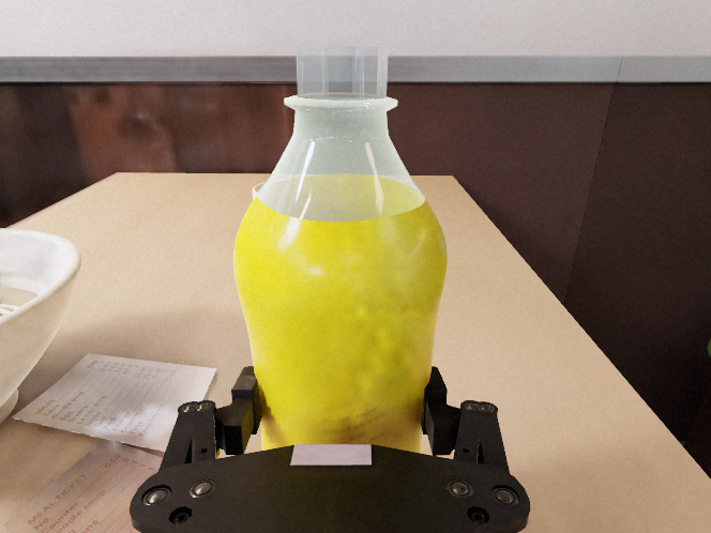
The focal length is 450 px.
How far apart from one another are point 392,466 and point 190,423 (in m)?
0.064

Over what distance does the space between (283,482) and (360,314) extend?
1.75 inches

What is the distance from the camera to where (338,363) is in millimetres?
127

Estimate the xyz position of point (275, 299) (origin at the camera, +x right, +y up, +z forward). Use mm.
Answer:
(-21, -9, 122)

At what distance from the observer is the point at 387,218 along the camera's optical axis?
12.2 centimetres

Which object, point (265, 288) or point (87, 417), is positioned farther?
point (87, 417)

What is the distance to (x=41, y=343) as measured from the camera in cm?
27.5

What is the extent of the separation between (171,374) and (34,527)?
0.128 metres

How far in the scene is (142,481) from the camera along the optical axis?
262 mm

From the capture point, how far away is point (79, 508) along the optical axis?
24.5 centimetres

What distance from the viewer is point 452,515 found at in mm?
98

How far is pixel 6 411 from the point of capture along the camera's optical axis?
30.8 cm

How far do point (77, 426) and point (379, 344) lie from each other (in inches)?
10.51

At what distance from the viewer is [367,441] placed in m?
0.147

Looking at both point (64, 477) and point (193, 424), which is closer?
point (193, 424)

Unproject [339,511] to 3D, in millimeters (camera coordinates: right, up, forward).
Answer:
(-3, -54, 99)
